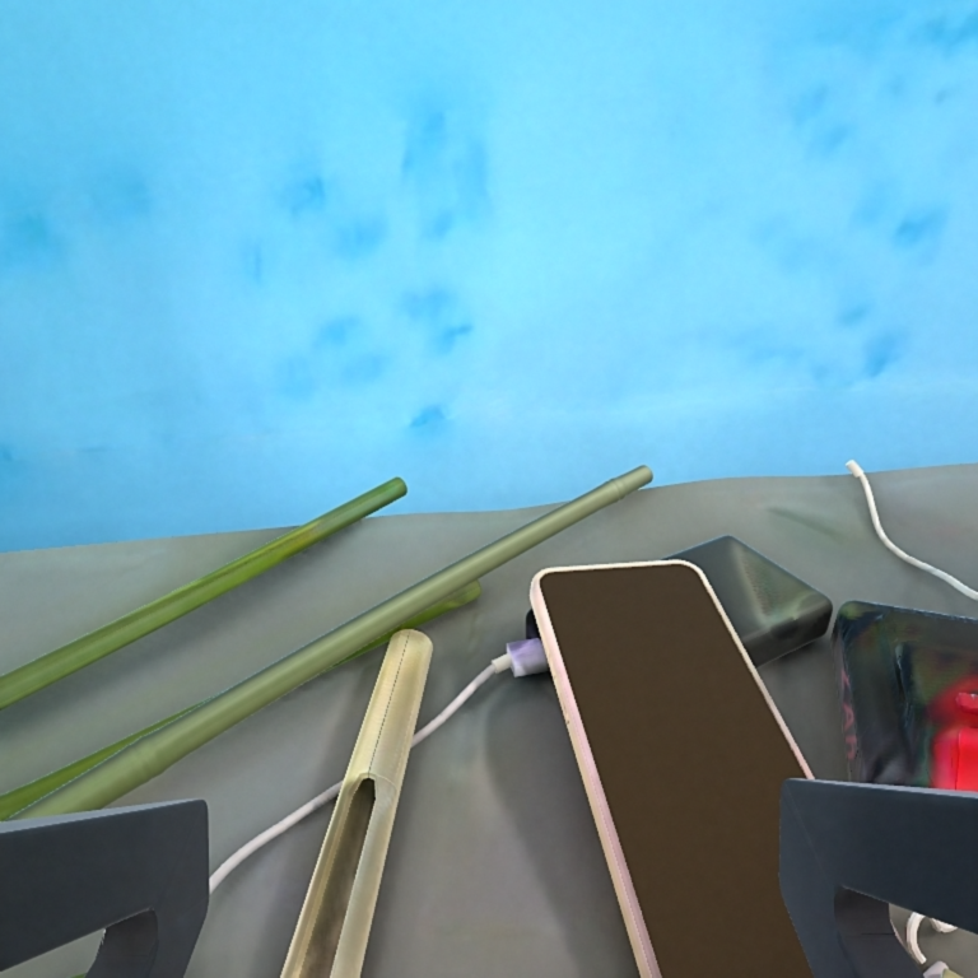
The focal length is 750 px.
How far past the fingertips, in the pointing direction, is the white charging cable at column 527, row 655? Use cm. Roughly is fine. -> 23 centimetres from the fingertips.
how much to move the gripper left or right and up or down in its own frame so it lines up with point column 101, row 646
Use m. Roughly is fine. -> To center point column 101, row 646 on the tool axis, the gripper moves 0.17 metres to the left and 0.04 metres down.
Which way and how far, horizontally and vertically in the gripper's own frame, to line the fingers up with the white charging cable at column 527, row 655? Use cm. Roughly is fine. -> The alignment correction needed for the white charging cable at column 527, row 655 in the end effector's frame is 2 centimetres to the right and 4 centimetres down.
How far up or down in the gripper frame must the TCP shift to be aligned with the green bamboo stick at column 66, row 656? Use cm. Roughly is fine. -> Go 4 centimetres down.
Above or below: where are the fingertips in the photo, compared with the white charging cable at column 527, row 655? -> The fingertips appear below the white charging cable at column 527, row 655 in the photo.
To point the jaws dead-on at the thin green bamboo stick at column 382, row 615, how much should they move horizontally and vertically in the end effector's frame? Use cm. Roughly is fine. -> Move 5 centimetres to the left and 2 centimetres down.
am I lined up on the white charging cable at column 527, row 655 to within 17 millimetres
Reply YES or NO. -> NO
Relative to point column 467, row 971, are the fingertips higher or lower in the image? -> In the image, the fingertips appear higher than point column 467, row 971.
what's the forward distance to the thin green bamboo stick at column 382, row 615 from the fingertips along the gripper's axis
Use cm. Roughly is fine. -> Estimated 23 centimetres.
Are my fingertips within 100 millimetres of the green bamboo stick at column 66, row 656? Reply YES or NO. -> NO
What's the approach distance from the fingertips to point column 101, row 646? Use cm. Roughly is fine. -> About 24 centimetres.
